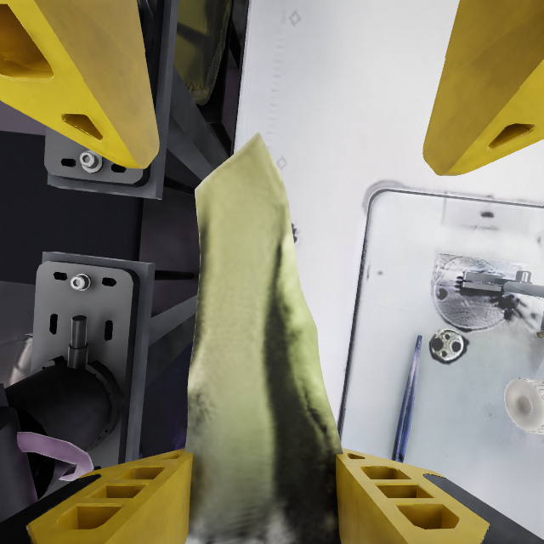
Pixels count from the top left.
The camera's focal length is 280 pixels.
the point at x=320, y=181 depth from viewpoint = 0.22 m
deeper of the point at x=284, y=3 and the point at x=533, y=383 = the point at x=284, y=3
closer to viewer the point at x=167, y=31 vs the point at x=195, y=503 = the point at x=195, y=503
the point at x=284, y=3 distance from the point at x=533, y=383 = 0.28 m
larger camera distance the point at x=440, y=260 or the point at x=4, y=470 = the point at x=440, y=260
